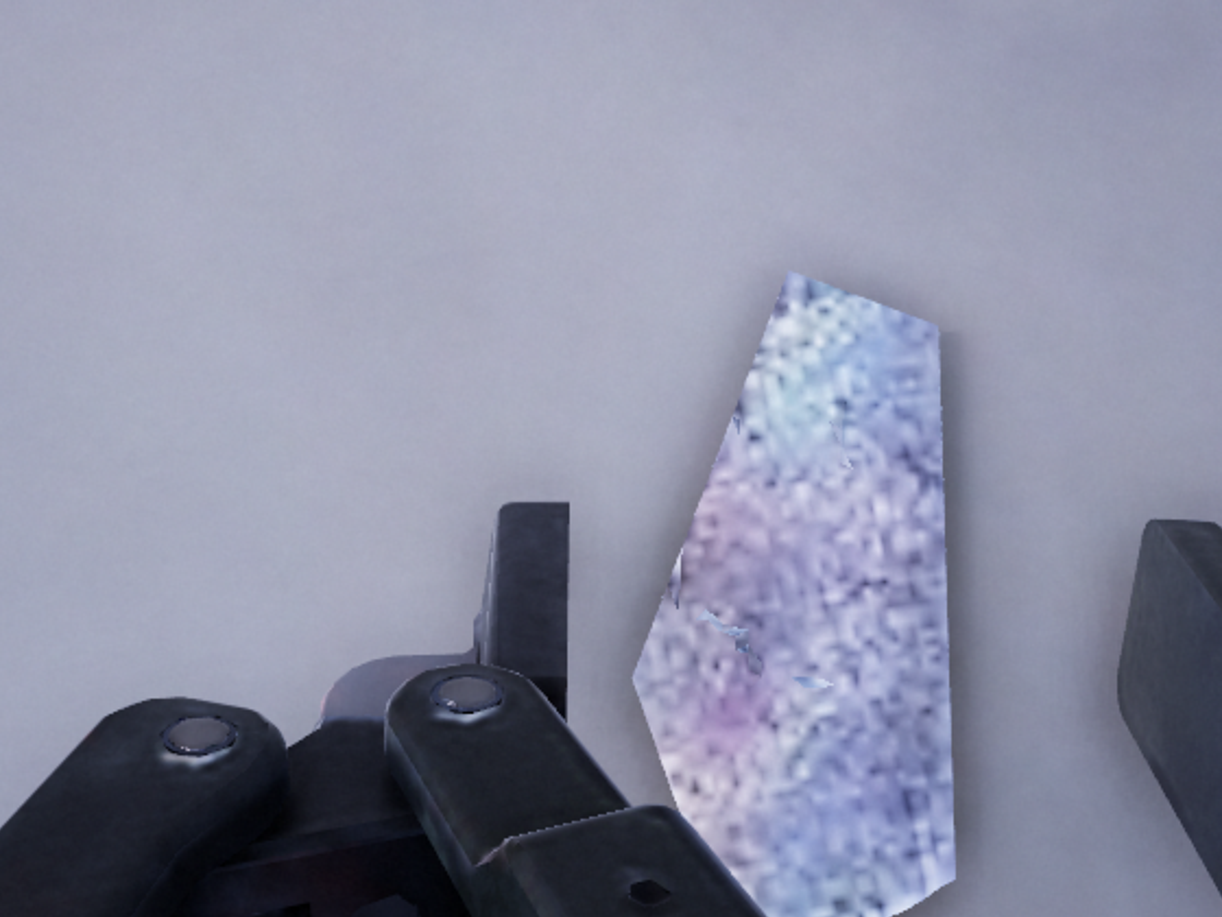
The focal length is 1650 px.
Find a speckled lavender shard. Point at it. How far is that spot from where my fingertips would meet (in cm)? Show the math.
Where the fingertips would meet: at (843, 577), depth ≈ 16.9 cm
Speckled lavender shard: at (743, 695), depth ≈ 17.1 cm
Ahead = object depth − fingertip depth = 17.1 − 16.9 = 0.2 cm
Right of the fingertips ≈ -1.0 cm
Down from the fingertips ≈ 1.2 cm
Straight-line distance = √(ahead² + right² + down²) = √(0.2² + (-1.0)² + 1.2²) = 1.6 cm
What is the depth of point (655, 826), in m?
0.10
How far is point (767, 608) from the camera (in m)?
0.17
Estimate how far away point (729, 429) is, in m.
0.18
